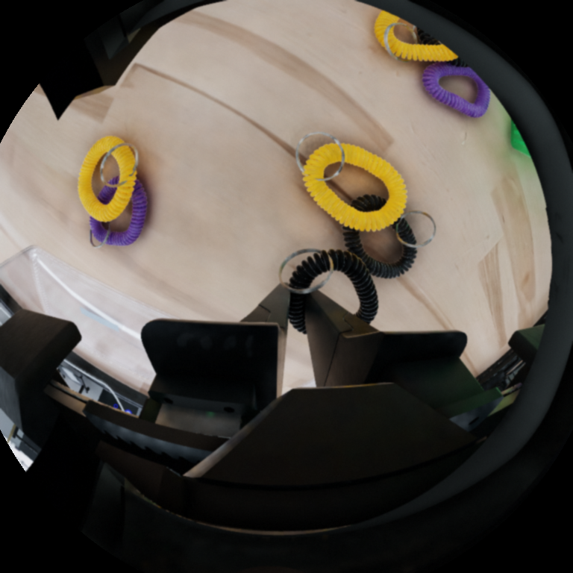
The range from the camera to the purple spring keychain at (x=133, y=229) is 11.2 cm.
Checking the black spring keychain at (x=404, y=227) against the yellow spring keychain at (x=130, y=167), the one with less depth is the yellow spring keychain.
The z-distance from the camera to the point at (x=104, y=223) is 11.6 cm.
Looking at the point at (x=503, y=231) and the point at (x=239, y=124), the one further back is the point at (x=503, y=231).
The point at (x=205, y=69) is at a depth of 7.0 cm.
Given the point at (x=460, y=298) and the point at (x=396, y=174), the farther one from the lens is the point at (x=460, y=298).
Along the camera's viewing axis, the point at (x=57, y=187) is 9.3 cm out.
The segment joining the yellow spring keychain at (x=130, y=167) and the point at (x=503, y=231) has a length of 27.6 cm.
